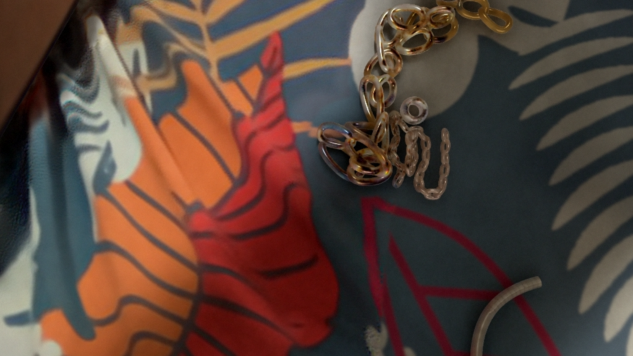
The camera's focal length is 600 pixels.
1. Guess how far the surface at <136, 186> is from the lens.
Estimated at 17.5cm.
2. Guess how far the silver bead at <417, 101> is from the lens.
Estimated at 17.9cm.
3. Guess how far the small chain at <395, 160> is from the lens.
Estimated at 17.7cm.
